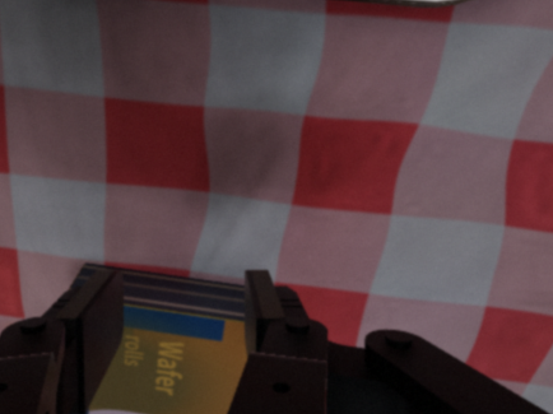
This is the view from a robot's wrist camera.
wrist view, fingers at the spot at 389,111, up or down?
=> up
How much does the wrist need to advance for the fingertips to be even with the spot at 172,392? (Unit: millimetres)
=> approximately 79 millimeters
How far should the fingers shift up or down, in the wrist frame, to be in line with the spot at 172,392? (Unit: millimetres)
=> down by 73 millimeters
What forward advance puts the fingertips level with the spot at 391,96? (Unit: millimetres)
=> approximately 56 millimeters
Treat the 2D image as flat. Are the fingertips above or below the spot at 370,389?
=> above
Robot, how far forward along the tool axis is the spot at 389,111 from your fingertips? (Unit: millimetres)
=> approximately 58 millimeters
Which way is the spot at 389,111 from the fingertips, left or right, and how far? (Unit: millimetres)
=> right by 79 millimeters
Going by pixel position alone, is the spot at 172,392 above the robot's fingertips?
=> no
